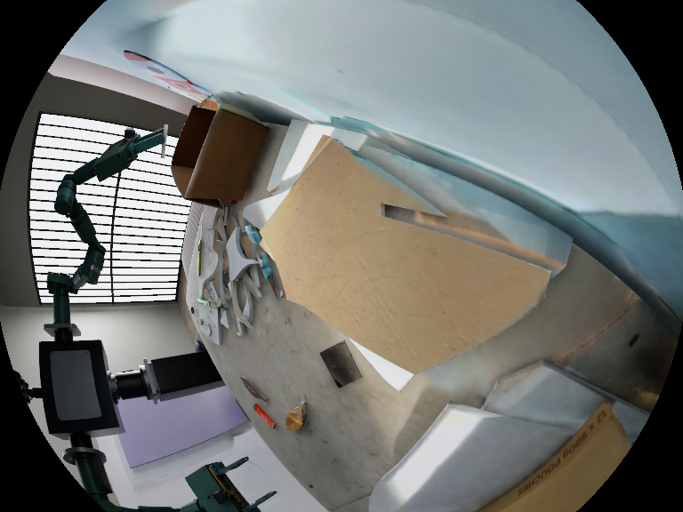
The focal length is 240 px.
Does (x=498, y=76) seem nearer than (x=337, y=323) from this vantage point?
Yes

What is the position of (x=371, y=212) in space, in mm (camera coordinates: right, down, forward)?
(35, -51, 278)

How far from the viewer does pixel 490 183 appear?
10.66 inches

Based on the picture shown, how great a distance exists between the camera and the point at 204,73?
310mm

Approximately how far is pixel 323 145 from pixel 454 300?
0.286m

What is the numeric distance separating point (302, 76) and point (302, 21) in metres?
0.118

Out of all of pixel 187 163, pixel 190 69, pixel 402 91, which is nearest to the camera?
pixel 402 91

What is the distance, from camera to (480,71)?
0.333 ft

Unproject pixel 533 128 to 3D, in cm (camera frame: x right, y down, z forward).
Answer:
(14.1, -9.4, 11.8)

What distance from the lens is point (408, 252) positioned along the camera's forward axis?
0.249 metres

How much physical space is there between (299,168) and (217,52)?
0.858 feet

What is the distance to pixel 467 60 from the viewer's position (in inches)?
3.88

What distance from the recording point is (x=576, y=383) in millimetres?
149

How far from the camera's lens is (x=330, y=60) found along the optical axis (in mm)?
174

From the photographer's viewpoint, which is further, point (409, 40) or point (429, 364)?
point (429, 364)

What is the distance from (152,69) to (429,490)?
991mm

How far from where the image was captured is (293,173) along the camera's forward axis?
0.440 metres

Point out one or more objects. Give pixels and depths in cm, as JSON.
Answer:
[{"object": "black square scrap", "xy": [333, 356], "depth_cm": 37.8}, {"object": "open cardboard box", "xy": [229, 146], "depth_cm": 43.7}]
